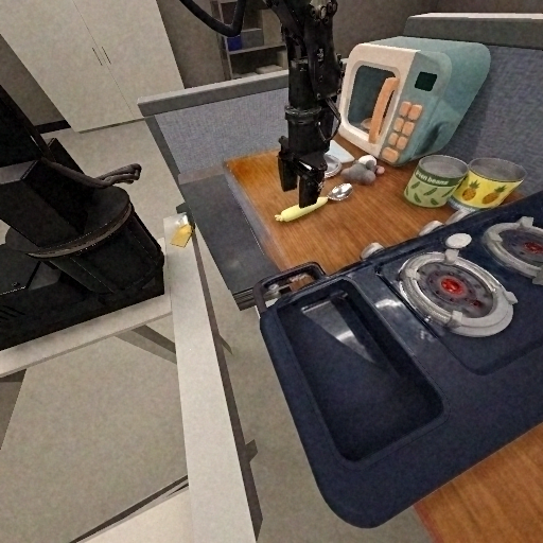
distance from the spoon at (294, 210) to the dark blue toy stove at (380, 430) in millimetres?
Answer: 274
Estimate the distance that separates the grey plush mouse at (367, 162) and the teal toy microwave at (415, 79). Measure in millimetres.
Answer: 121
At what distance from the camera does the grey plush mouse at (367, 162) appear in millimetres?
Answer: 353
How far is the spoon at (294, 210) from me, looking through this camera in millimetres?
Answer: 313
